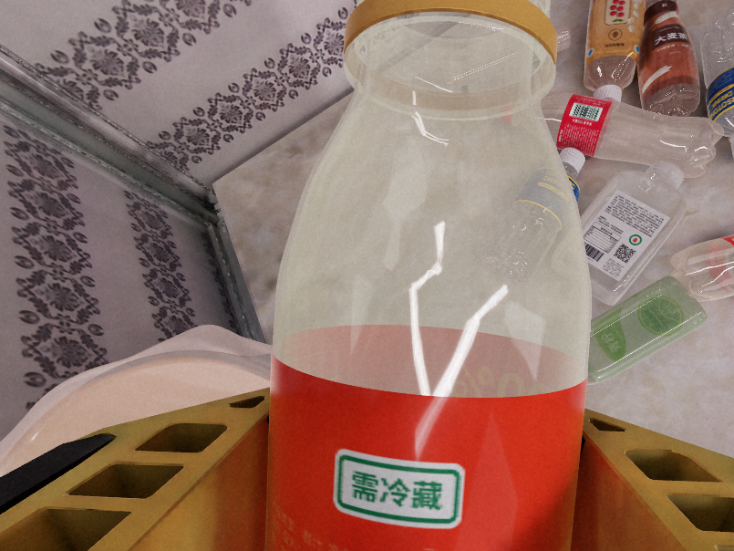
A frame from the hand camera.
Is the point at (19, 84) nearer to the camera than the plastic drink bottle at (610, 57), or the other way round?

The plastic drink bottle at (610, 57) sits closer.

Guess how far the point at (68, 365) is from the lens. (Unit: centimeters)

I'd estimate 39.8 cm.

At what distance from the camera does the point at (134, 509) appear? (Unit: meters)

The point at (134, 509) sits about 0.053 m away.

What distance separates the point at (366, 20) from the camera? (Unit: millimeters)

67 mm or so.

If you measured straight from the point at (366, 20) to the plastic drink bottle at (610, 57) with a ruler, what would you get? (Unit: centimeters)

51.1 cm

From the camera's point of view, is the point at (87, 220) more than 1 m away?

no

